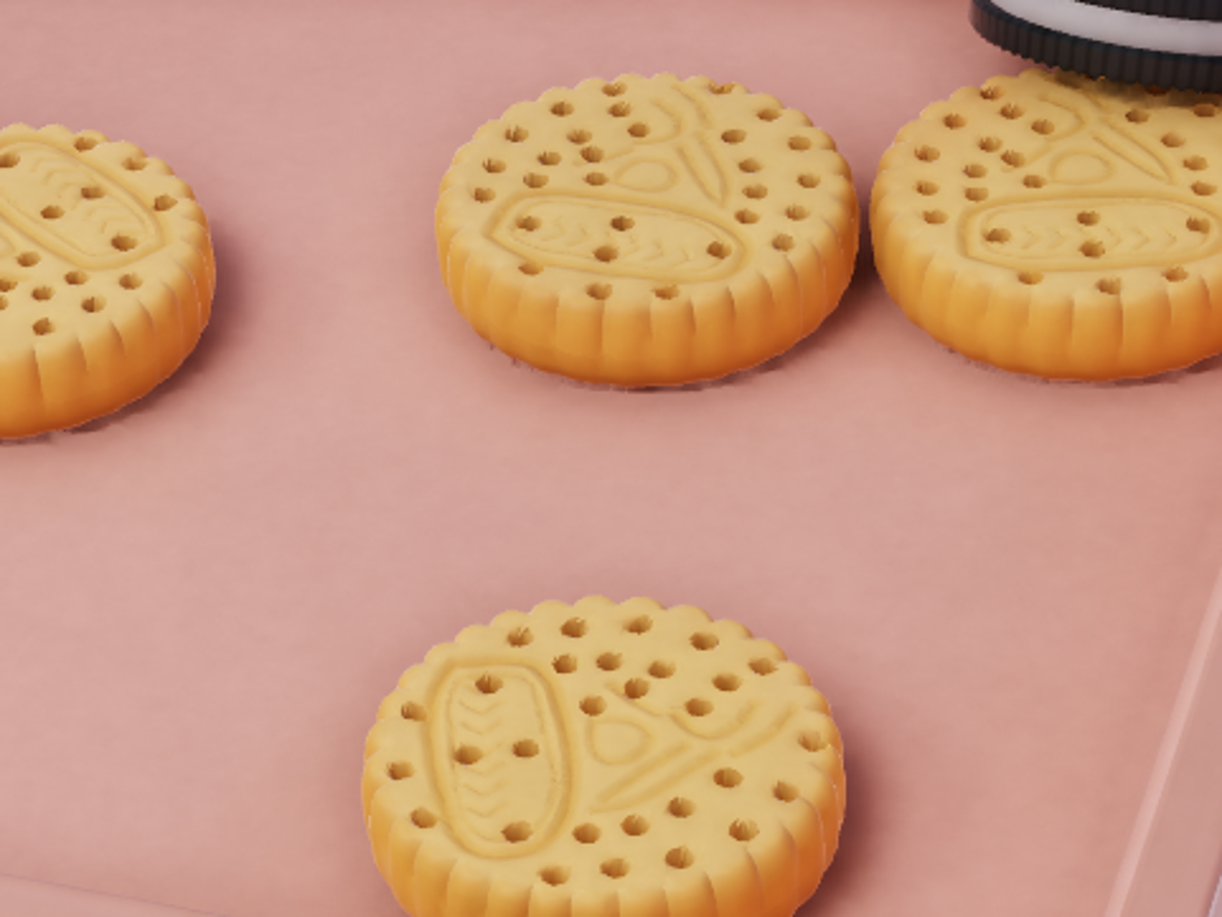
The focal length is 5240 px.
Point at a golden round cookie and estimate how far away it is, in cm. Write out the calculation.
Position in the image: (760, 227)
Endpoints: (437, 239), (858, 219)
Apparent size = sqrt((858 - 437)^2 + (239 - 219)^2) = 421 px
True size: about 4.9 cm
Distance from the camera = focal length * true size / apparent size = 5240 * 4.9 / 421 = 61.0 cm
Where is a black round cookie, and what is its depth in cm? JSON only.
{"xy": [1045, 6], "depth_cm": 61.9}
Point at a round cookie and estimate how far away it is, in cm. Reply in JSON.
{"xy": [1149, 219], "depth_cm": 59.9}
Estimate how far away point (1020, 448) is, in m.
0.59
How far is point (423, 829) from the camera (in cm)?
52.8
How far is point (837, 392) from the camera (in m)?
0.60
